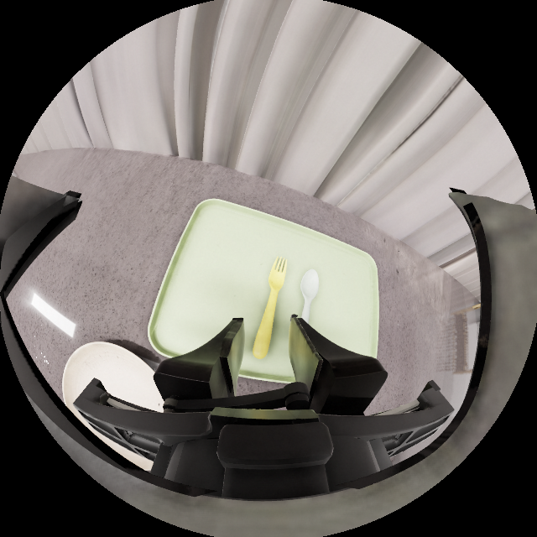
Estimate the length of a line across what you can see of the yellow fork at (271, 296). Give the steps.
Physical span: about 15.8 cm
Endpoints: (258, 359), (281, 256)
Apparent span = sqrt((281 - 258)^2 + (359 - 256)^2) = 106 px
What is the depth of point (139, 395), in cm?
17.2
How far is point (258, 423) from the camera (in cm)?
2.7
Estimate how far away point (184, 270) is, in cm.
26.1
